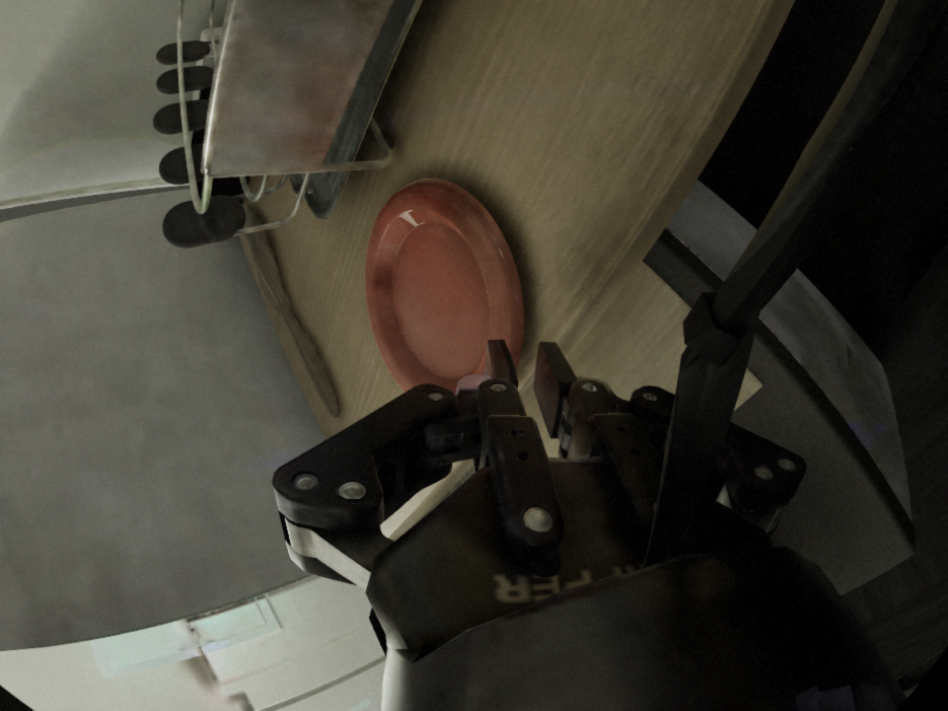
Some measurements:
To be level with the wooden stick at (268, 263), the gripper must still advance 32.1 centimeters.
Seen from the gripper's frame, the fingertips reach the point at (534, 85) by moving 1.0 centimeters to the right, 11.3 centimeters up and 3.5 centimeters forward.
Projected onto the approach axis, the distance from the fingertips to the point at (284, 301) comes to 28.2 centimeters.
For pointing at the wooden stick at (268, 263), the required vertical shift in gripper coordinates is down.
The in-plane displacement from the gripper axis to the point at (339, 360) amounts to 12.3 centimeters to the left and 9.0 centimeters down.
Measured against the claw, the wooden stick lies left.
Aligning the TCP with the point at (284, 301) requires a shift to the left.
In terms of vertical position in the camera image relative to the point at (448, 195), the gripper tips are further down.
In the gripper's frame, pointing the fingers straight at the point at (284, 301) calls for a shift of 20.9 centimeters to the left and 6.6 centimeters down.
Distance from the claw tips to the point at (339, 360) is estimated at 24.1 centimeters.
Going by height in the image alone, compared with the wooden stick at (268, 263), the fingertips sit lower.
